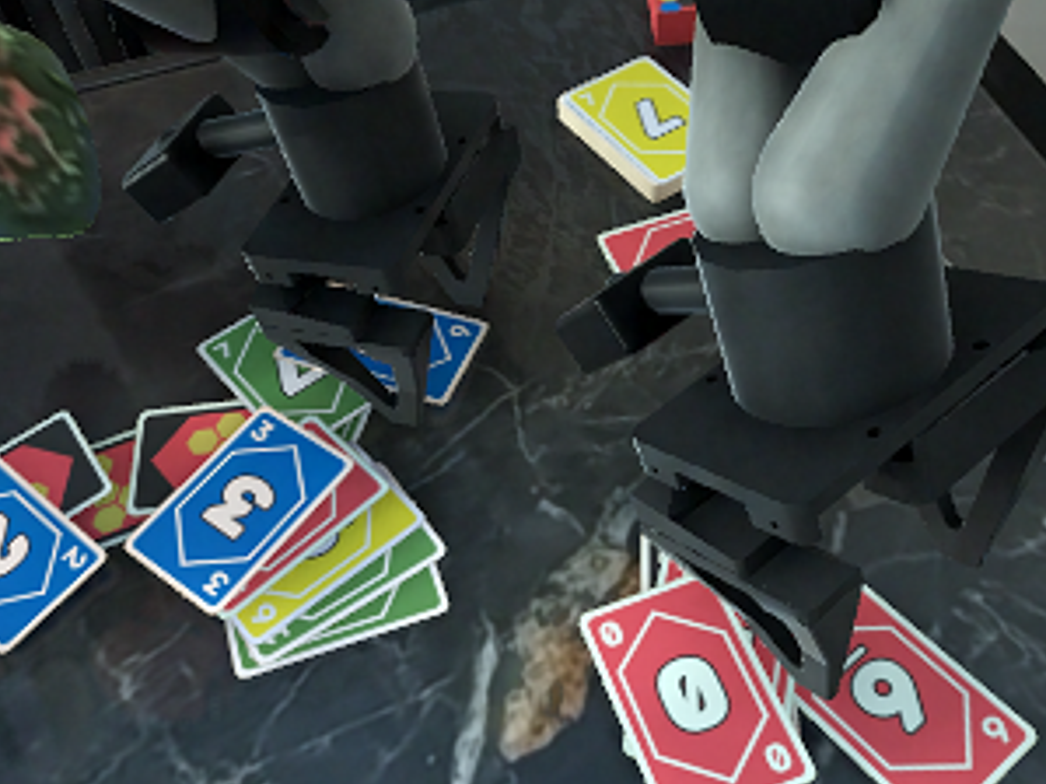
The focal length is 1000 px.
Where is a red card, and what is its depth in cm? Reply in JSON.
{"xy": [711, 687], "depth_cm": 36.3}
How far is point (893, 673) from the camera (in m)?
0.365
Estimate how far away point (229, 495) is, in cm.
41.9
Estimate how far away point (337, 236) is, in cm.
35.5
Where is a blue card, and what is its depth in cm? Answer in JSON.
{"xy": [267, 502], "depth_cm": 41.6}
